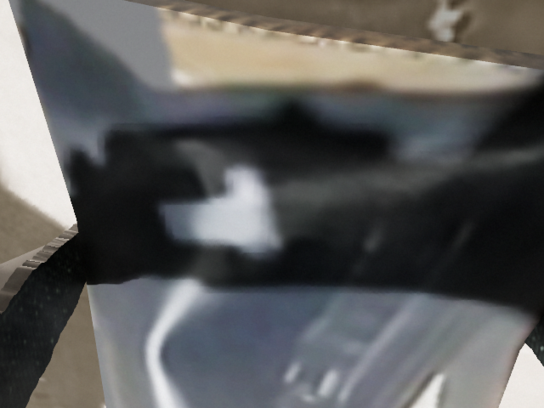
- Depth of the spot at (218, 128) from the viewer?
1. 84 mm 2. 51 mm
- 1. 84 mm
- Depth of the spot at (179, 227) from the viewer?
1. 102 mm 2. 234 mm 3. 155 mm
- 1. 102 mm
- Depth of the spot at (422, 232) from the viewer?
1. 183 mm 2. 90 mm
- 2. 90 mm
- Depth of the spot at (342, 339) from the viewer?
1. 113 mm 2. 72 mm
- 1. 113 mm
